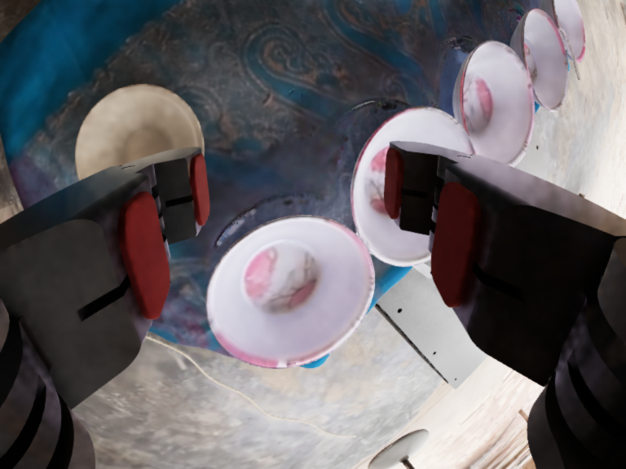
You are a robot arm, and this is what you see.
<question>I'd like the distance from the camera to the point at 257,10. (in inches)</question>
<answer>About 8.4 inches.</answer>
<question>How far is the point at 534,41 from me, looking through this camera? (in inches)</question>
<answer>Maybe 12.5 inches.</answer>
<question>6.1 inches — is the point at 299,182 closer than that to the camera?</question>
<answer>no</answer>
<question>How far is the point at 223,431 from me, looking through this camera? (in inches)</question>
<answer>About 39.2 inches.</answer>
